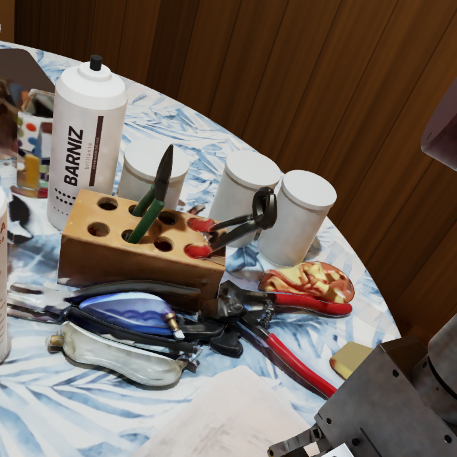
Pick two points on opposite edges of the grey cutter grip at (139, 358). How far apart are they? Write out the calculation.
Actual size ~ 15.0 cm
Opposite edges: (50, 341), (195, 369)
Size in the image = sqrt((195 - 50)**2 + (369 - 341)**2) = 148 px
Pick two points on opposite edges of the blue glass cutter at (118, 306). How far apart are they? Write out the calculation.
Actual size ~ 9.6 cm
Opposite edges: (85, 300), (175, 319)
Size in the image = sqrt((175 - 85)**2 + (319 - 300)**2) = 92 px
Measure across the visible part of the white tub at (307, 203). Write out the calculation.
Actual size ~ 13.0 cm
Opposite edges: (273, 261), (316, 175)
Size in the image = sqrt((316 - 273)**2 + (261 - 175)**2) = 96 px
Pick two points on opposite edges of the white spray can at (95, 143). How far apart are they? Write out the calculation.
Actual size ~ 7.5 cm
Opposite edges: (51, 140), (120, 145)
Size in the image = sqrt((120 - 51)**2 + (145 - 140)**2) = 69 px
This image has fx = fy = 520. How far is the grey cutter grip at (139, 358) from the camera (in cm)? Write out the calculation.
Depth = focal length * actual size / size in the image = 520 * 15.0 / 148 = 52.7 cm
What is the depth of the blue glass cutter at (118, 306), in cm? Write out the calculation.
Depth = focal length * actual size / size in the image = 520 * 9.6 / 92 = 54.3 cm
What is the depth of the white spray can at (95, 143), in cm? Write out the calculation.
Depth = focal length * actual size / size in the image = 520 * 7.5 / 69 = 56.5 cm
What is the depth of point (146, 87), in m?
0.981
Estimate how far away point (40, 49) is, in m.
1.811
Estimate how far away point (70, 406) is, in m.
0.485
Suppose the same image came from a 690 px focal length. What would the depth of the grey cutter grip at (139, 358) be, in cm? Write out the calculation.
Depth = focal length * actual size / size in the image = 690 * 15.0 / 148 = 69.9 cm
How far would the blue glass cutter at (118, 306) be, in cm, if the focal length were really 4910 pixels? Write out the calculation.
Depth = focal length * actual size / size in the image = 4910 * 9.6 / 92 = 512.3 cm
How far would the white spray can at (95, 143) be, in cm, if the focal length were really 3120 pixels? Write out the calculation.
Depth = focal length * actual size / size in the image = 3120 * 7.5 / 69 = 339.1 cm
